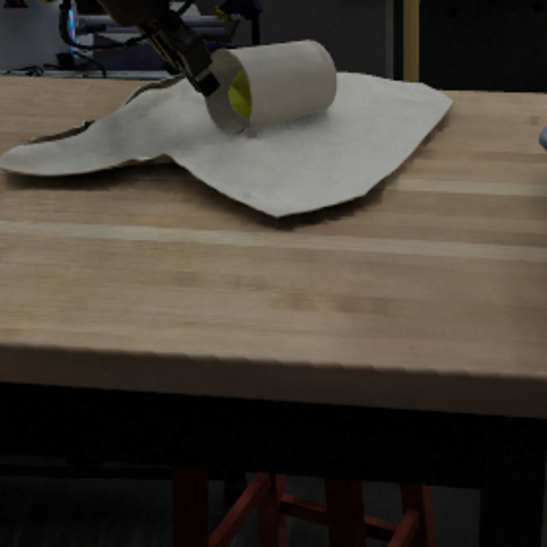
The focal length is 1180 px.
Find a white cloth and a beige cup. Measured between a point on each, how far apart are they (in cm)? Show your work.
White cloth: pixel (345, 156), depth: about 123.3 cm
Beige cup: pixel (290, 95), depth: about 125.9 cm
Difference in the image plane: about 8.8 cm
Depth difference = 125.9 - 123.3 = 2.6 cm
Straight-line distance = sqrt(difference in the image plane^2 + depth difference^2) = sqrt(8.8^2 + 2.6^2) = 9.2 cm
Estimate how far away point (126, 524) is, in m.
2.150
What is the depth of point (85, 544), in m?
2.106
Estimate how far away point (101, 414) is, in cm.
95.2
